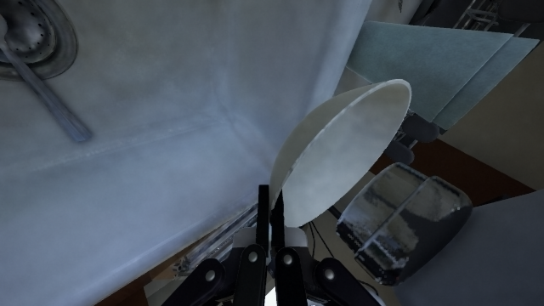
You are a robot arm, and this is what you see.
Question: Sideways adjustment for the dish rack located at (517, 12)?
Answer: Approximately 29.7 centimetres right.

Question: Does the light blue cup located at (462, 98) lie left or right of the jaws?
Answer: Right, no doubt.

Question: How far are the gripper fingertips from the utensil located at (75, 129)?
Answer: 31.3 centimetres from the fingertips.

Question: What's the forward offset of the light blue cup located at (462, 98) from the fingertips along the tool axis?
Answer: About 7.6 centimetres along the axis.

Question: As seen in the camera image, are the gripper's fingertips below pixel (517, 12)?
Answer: Yes.

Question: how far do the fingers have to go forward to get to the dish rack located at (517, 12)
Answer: Around 20.3 centimetres forward.

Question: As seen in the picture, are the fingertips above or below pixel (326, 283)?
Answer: The fingertips appear above pixel (326, 283) in the picture.

